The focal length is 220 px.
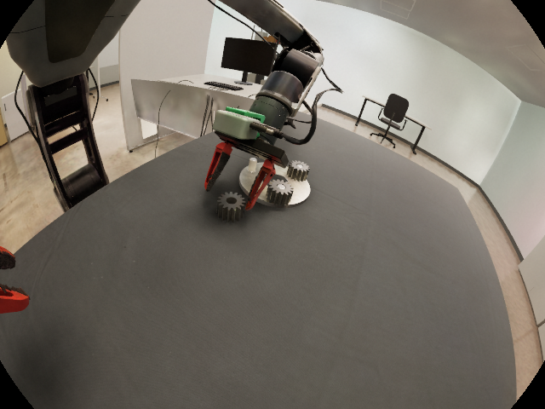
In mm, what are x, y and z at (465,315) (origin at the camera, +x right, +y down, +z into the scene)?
(343, 198, 238)

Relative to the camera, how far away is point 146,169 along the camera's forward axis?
370 mm

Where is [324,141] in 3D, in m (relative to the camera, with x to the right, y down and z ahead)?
(0.169, -0.205, 0.665)

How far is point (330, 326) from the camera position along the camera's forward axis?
0.714ft

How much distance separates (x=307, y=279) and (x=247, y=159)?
298mm

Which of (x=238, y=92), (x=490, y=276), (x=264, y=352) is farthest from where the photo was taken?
(x=238, y=92)

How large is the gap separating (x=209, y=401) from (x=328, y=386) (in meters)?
0.119

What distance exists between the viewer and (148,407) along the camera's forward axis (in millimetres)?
110

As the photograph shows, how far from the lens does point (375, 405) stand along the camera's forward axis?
5.59 inches

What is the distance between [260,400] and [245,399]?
1.4 centimetres

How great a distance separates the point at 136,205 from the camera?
295 millimetres

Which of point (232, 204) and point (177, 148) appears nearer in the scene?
point (232, 204)

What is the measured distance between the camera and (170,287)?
21.6 centimetres

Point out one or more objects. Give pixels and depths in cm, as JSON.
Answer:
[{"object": "gear", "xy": [272, 190], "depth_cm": 33.9}]

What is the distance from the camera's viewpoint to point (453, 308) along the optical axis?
25.0 centimetres

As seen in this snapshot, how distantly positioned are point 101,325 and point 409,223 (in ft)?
1.820

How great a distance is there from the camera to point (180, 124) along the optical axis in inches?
62.33
